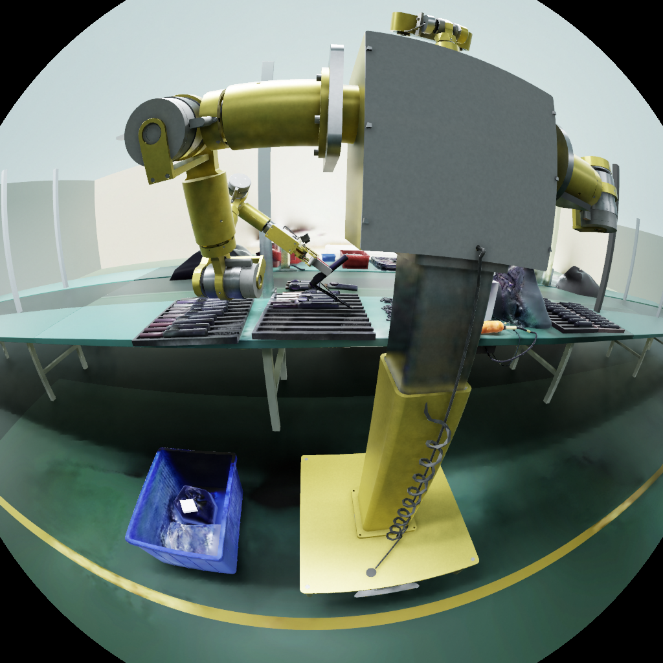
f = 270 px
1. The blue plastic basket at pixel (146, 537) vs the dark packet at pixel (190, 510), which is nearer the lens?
The blue plastic basket.
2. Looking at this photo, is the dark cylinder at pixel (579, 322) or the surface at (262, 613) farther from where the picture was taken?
The dark cylinder at pixel (579, 322).
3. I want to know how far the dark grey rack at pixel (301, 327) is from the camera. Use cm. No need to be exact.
73 cm.
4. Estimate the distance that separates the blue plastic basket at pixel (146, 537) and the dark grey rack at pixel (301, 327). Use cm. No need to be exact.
94 cm.
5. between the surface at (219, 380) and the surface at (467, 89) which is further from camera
The surface at (219, 380).
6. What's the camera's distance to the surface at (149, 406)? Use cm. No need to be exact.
141 cm.
